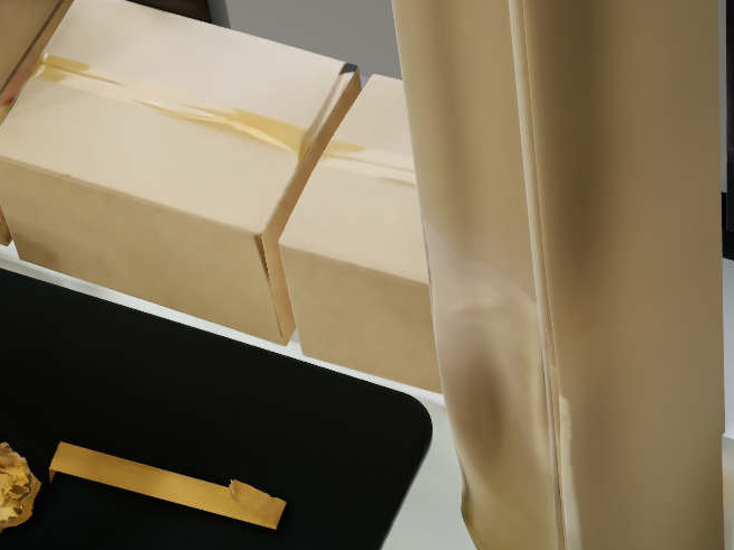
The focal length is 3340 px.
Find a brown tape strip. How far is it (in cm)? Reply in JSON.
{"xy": [242, 497], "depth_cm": 434.6}
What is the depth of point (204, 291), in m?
4.414
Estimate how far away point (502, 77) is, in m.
3.584
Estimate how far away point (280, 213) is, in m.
4.269
